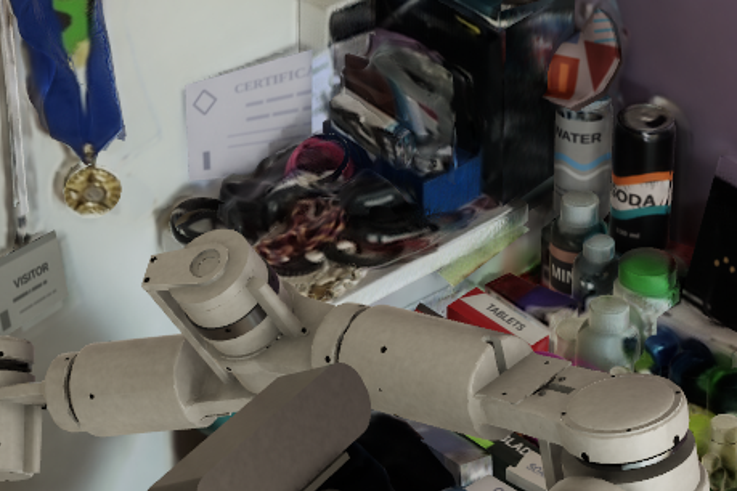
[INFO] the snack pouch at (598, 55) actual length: 9 cm
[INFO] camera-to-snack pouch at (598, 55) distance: 317 cm
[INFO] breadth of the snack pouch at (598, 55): 6 cm
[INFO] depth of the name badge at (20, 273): 305 cm
